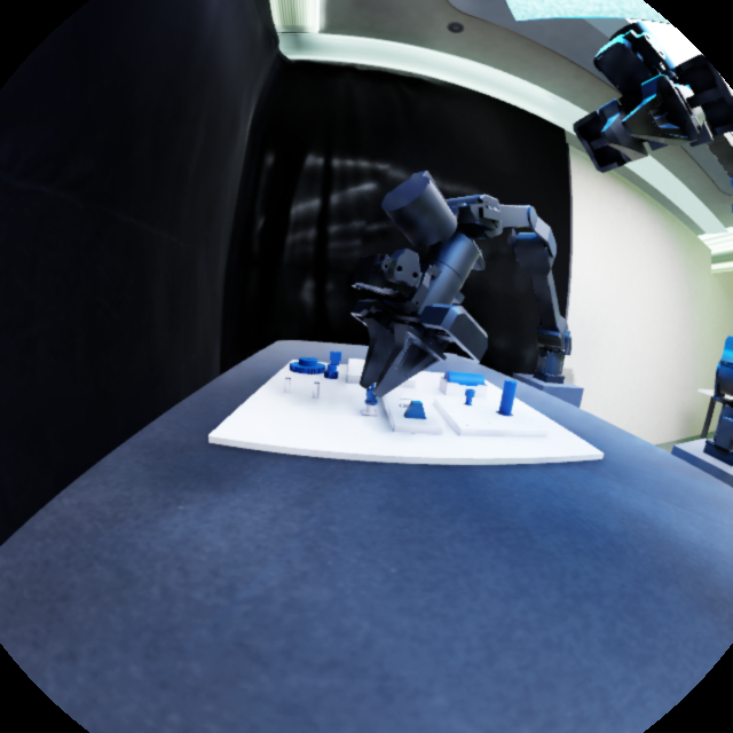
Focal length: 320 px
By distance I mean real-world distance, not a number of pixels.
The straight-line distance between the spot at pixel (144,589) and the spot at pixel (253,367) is 47.9 centimetres.
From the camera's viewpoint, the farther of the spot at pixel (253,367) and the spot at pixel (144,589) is the spot at pixel (253,367).
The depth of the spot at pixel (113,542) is 10.6 centimetres.
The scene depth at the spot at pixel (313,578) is 12.0 centimetres.
